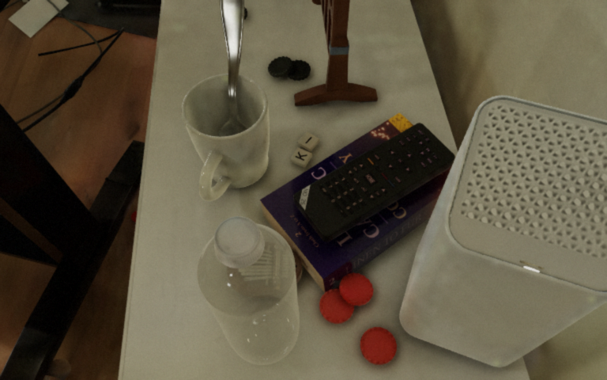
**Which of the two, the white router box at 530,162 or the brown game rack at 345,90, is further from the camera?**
The brown game rack is the farther one.

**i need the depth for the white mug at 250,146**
About 45.2 cm.

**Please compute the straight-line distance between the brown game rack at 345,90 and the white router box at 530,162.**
30.8 cm

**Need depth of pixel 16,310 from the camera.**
Roughly 108.2 cm.

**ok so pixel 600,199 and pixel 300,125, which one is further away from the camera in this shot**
pixel 300,125

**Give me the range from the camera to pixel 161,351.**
Roughly 42.7 cm from the viewpoint.

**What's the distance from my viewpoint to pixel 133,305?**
The depth is 45.0 cm.

